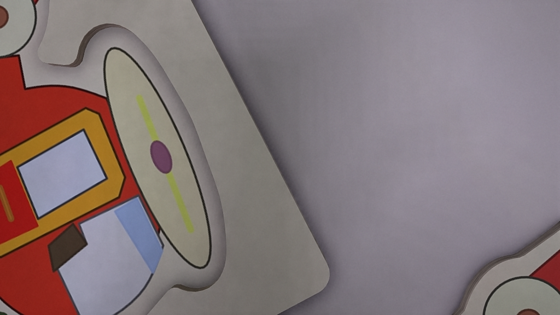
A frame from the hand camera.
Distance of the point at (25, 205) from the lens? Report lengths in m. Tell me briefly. Estimated at 0.115m.
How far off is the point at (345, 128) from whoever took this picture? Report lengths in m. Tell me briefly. Estimated at 0.116m.
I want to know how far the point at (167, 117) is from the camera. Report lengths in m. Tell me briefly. Maybe 0.114m.
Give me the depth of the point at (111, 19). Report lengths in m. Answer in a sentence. I'd say 0.111m.
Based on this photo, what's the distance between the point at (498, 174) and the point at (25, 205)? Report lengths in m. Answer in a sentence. They're about 0.093m apart.
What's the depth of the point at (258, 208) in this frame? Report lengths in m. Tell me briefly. Roughly 0.110m from the viewpoint.
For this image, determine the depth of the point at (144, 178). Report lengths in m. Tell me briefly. Close to 0.114m.
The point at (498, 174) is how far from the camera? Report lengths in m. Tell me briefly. Close to 0.115m.
